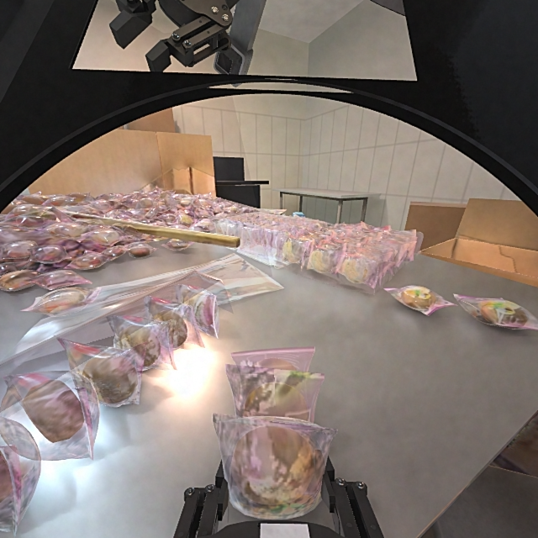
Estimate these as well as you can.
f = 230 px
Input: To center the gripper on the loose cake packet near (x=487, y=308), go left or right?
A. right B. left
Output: A
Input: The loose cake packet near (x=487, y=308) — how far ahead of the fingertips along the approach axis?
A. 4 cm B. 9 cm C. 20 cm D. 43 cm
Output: C
